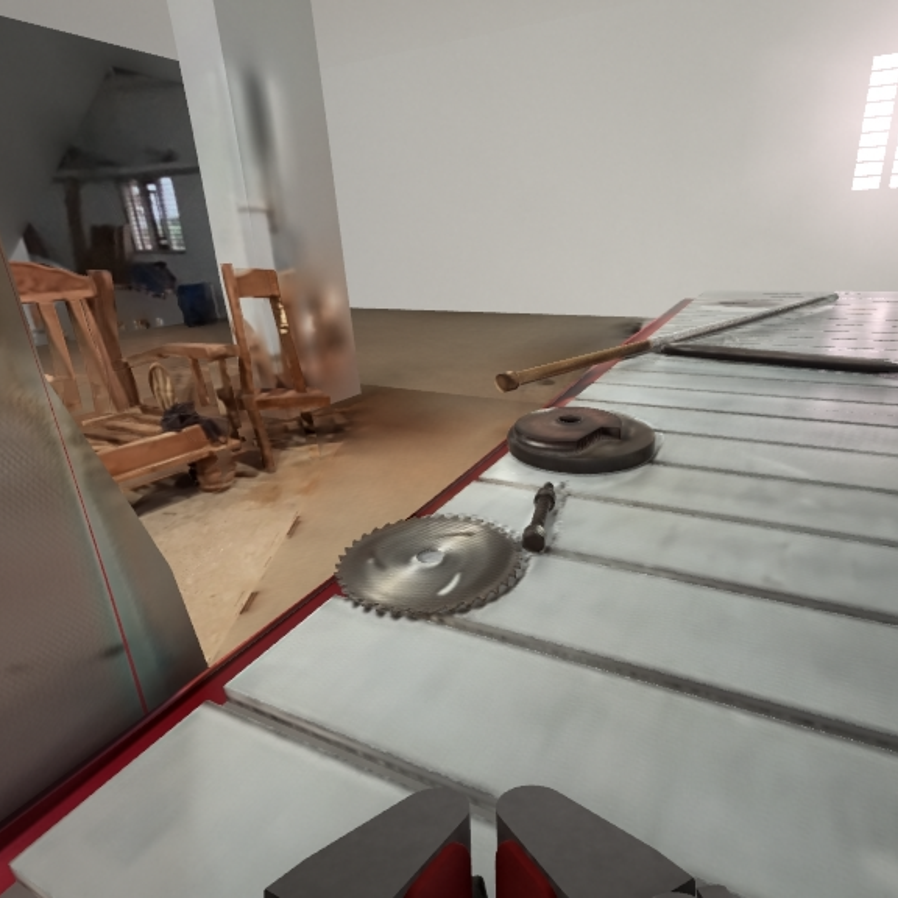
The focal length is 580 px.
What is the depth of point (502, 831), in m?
0.15
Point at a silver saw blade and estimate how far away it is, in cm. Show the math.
Location: (476, 549)
Opposite edges: (335, 565), (520, 565)
Size in pixels = 520 - 335 = 185 px
Real size: about 11.6 cm
Distance = focal length * real size / size in pixels = 580 * 11.6 / 185 = 36.4 cm
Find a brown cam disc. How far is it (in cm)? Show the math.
Location: (546, 426)
Opposite edges: (514, 431), (621, 431)
Size in pixels = 621 - 514 = 107 px
Real size: about 9.8 cm
Distance = focal length * real size / size in pixels = 580 * 9.8 / 107 = 53.1 cm
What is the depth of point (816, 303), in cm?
141.7
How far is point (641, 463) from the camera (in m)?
0.51
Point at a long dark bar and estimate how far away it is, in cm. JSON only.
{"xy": [806, 360], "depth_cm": 82.0}
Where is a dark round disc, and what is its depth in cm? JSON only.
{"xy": [594, 457], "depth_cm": 49.0}
